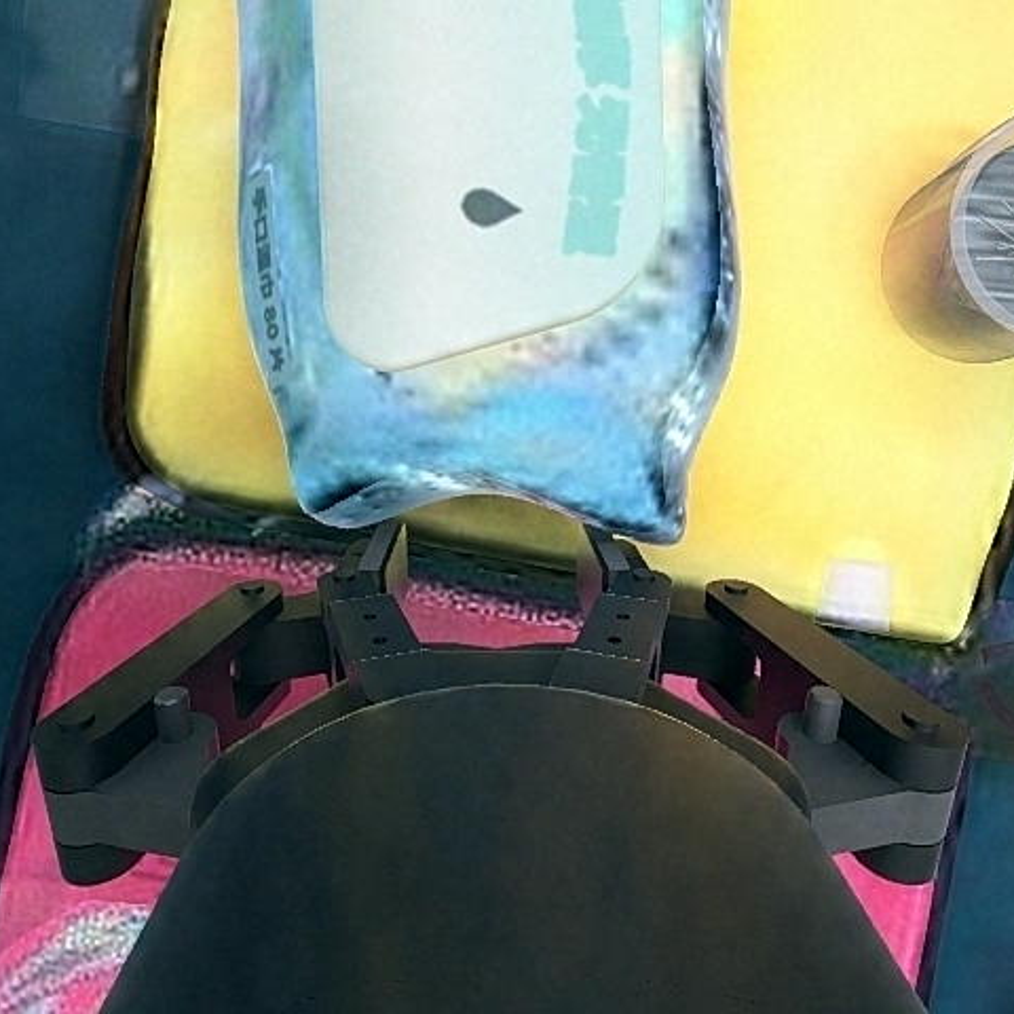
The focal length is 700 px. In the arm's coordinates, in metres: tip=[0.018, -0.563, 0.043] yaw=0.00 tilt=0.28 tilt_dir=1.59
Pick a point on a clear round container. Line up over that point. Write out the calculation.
Clear round container: pixel (907, 271)
Where the gripper would land: (491, 552)
Gap right in the image: about 0.120 m
Gap up in the image: about 0.083 m
Image right, in the arm's axes = (cos(yaw), sin(yaw)) = (cos(0.00), sin(0.00)) = (1.000, 0.000)
Image up, in the arm's axes = (-sin(yaw), cos(yaw)) = (0.000, 1.000)
Move = gap right * image right + gap up * image up = 0.120 * (1.000, 0.000) + 0.083 * (0.000, 1.000) = (0.120, 0.083) m
Target = tip + move = (0.018, -0.563) + (0.120, 0.083) = (0.138, -0.480) m
Length of the move = sqrt(0.120^2 + 0.083^2) = 0.146 m
Already lined up (within 0.02 m)? 0.146 >= 0.02, so no
